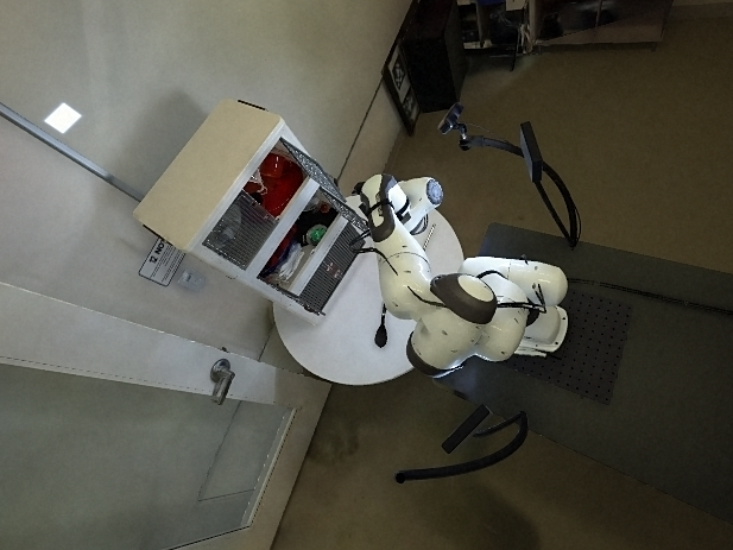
Can you measure point (x=446, y=404) to point (x=131, y=59)? (in meters) A rough figure will do.
Answer:
2.02 m
Point (x=446, y=404) is it farther from camera than point (x=457, y=471)?
Answer:
yep
Tell me the distance between point (x=490, y=203) and point (x=71, y=330). (in meters) A rough figure will do.
Answer:
2.21 m
Pick the farther one: point (x=71, y=330) or point (x=339, y=469).
Answer:
point (x=339, y=469)
Taking point (x=131, y=59) as the closer one, how much farther is point (x=490, y=203)? (in meters) A rough figure will do.
Answer:
1.35 m
Give an estimate of the distance between point (x=339, y=469) and point (x=457, y=471). (in meters) A rough figure will do.
Answer:
1.37 m
Can you tell how far point (x=558, y=298) is from the camera? (in meters) A rough figure will do.
Answer:
0.92 m
